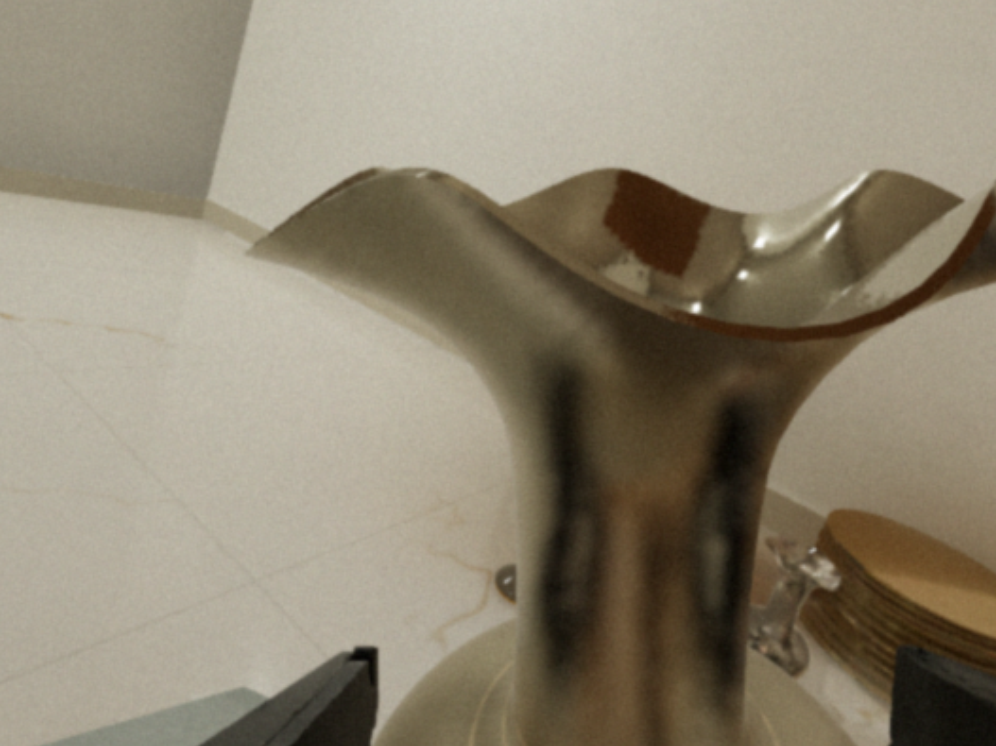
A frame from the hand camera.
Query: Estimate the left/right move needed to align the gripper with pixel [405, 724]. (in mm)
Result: 34 mm to the left
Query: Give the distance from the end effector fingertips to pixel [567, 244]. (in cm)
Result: about 6.5 cm
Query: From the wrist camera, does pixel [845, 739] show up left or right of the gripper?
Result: right
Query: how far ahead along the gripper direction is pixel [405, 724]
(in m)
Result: about 0.011 m
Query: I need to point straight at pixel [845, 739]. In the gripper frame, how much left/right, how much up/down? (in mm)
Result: 36 mm to the right / 17 mm down
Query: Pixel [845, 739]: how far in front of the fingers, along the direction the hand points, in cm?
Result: about 1.0 cm
